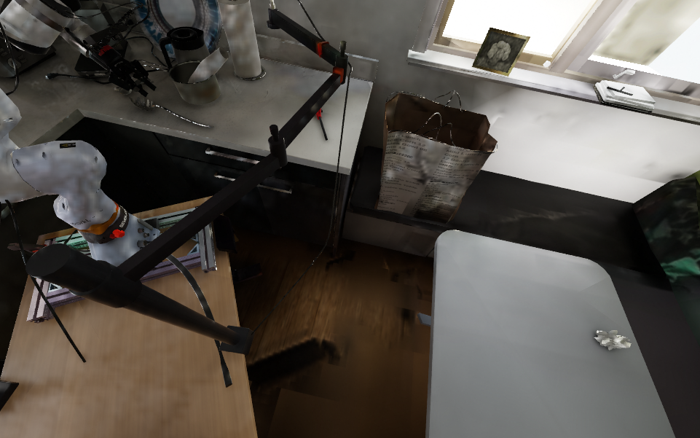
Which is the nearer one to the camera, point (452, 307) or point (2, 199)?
point (2, 199)

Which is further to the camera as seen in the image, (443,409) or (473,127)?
(473,127)

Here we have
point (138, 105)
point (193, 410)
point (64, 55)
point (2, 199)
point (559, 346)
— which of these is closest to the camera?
point (2, 199)

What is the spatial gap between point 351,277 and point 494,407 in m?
1.04

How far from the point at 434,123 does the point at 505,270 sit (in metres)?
0.70

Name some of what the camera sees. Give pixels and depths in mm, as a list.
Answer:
- jug [192, 49]: 1038 mm
- white paper towel roll [244, 41]: 1070 mm
- crumpled wrapper [610, 344]: 858 mm
- metal pot [197, 92]: 1016 mm
- curved grey sheet [205, 68]: 994 mm
- paper bag [427, 184]: 1161 mm

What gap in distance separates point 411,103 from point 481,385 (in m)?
1.07

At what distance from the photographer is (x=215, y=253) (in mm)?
904

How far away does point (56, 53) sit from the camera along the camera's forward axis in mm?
1163

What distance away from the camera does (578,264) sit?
1.05 metres

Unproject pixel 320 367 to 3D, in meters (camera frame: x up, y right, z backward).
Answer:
(-0.834, -0.165, -1.389)

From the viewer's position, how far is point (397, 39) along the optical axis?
115.5cm

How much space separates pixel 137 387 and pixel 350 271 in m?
1.19

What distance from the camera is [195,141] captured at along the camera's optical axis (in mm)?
1049

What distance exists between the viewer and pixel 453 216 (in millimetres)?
1406

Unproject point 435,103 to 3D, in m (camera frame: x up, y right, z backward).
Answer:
(0.491, 0.361, -1.065)

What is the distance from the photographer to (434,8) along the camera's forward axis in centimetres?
103.4

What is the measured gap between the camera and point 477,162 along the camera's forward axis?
101.8 cm
